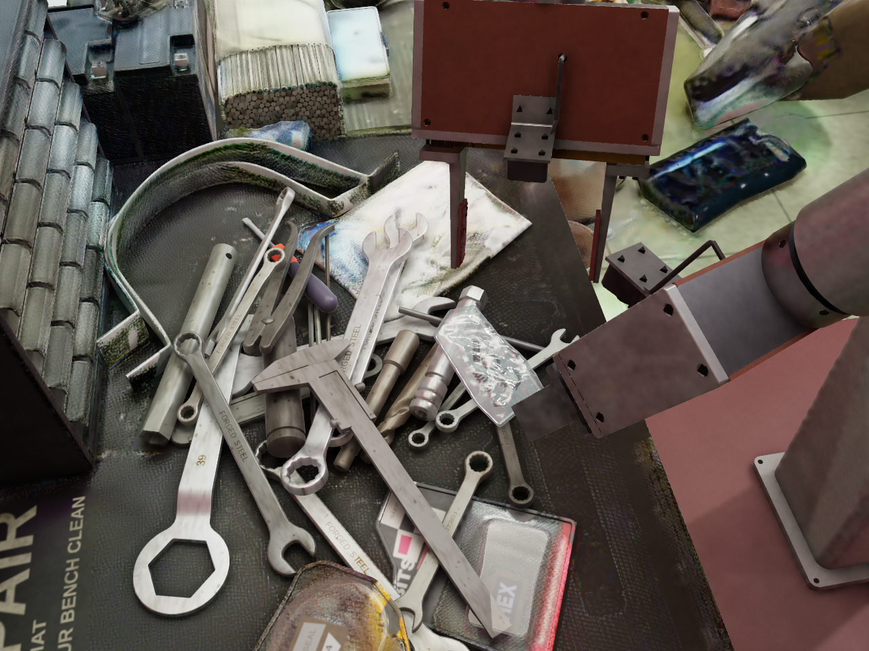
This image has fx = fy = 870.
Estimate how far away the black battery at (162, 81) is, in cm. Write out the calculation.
Actual size ≈ 12.3 cm
Endpoints: (147, 14), (179, 151)
Apparent size = √((179 - 147)² + (151 - 14)²) = 141 px
Distance from the camera = focal length × actual size / apparent size = 870 × 12.3 / 141 = 75.9 cm
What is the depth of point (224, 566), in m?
0.552
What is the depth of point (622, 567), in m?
0.551
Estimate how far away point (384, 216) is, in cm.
75.0
